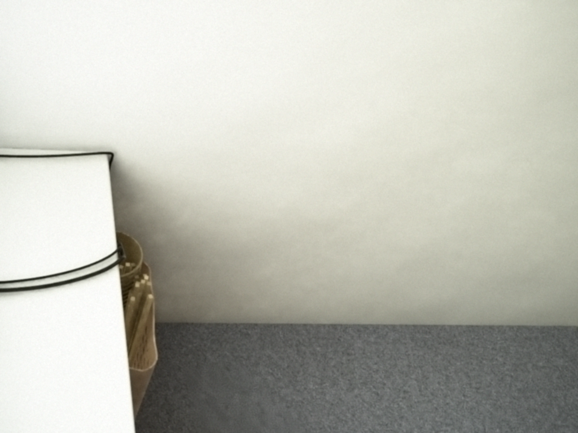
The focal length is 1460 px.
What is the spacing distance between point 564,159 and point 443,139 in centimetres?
13.6

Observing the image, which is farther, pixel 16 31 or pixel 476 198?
pixel 476 198

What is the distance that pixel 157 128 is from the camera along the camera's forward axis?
4.317 ft

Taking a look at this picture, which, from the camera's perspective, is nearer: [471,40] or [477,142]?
[471,40]

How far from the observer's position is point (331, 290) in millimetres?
1550

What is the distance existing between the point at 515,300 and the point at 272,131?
1.373ft

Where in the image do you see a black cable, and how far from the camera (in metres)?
[73, 281], 1.219 metres

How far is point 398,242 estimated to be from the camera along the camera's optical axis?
59.15 inches

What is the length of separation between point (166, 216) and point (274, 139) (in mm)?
142

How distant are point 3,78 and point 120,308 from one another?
0.724 feet

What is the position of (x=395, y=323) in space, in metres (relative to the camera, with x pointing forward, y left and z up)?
(1.616, -0.119, -0.119)

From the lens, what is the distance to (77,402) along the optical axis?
45.16 inches

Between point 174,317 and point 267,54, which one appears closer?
point 267,54

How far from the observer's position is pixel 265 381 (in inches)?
60.08

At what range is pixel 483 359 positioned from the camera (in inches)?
63.43

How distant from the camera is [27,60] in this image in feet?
4.026

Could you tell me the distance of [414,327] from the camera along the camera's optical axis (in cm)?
161.9

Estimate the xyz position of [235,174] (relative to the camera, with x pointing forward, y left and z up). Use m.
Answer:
(1.381, 0.051, 0.040)
